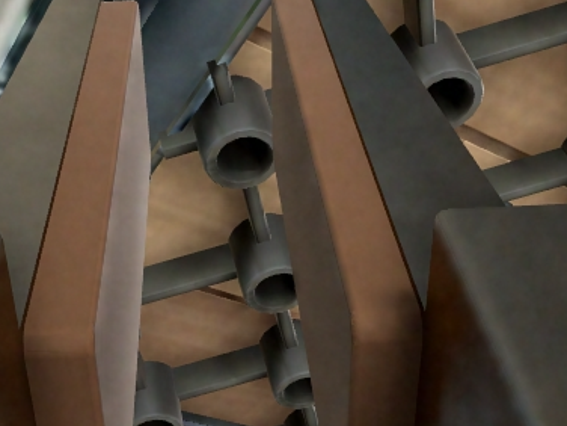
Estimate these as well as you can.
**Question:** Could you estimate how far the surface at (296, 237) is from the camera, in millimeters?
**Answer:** It's roughly 66 millimeters from the lens.

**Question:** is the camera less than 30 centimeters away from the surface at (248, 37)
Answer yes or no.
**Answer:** yes

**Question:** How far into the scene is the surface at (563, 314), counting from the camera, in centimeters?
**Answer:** Close to 3.2 centimeters.

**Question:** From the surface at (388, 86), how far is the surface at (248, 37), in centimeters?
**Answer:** Somewhere around 7.3 centimeters.

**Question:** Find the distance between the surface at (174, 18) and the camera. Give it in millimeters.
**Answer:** Estimated at 129 millimeters.

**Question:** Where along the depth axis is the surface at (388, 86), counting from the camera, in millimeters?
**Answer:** 62 millimeters, roughly.

